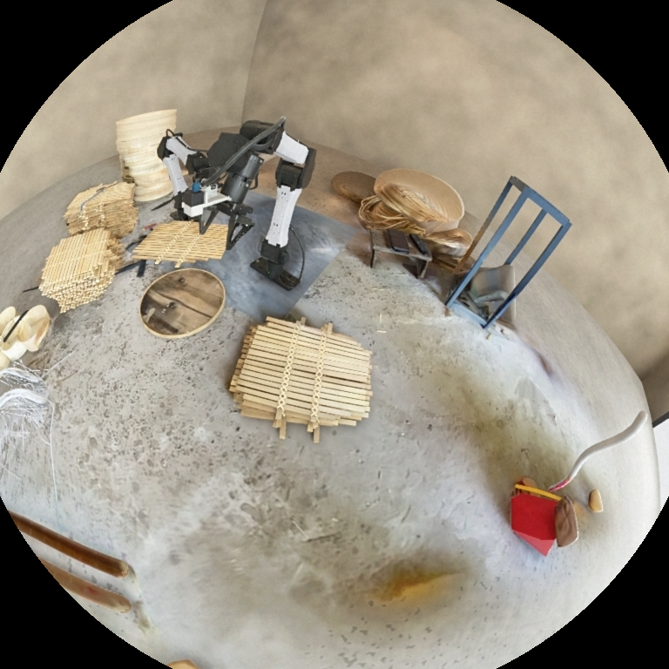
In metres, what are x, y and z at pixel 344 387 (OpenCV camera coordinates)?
(0.026, 0.135, 0.646)

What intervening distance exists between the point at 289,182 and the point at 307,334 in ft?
1.469

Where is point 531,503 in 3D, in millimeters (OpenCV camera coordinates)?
(644, 550, 528)

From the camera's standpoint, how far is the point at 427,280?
1.130m

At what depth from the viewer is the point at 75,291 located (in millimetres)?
559

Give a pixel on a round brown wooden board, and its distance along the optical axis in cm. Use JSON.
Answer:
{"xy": [176, 300], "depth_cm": 72.0}

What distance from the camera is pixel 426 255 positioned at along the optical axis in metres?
1.022

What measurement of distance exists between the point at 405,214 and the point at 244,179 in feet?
3.014

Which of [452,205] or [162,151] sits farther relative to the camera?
[452,205]

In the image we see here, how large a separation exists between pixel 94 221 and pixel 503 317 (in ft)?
6.706

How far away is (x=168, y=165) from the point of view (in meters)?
0.781

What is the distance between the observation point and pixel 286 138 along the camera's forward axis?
45.8 cm

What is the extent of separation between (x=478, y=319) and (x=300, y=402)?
0.868 meters

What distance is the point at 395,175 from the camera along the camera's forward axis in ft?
4.787

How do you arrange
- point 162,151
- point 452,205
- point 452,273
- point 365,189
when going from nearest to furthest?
point 162,151
point 452,273
point 452,205
point 365,189

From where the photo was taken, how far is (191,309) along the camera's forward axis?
717 mm

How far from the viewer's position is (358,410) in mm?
611

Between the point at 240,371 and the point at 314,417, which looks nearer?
the point at 314,417

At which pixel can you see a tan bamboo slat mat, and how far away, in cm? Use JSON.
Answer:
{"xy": [211, 240], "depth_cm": 76.9}

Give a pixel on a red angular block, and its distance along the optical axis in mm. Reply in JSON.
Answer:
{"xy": [542, 530], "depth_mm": 424}
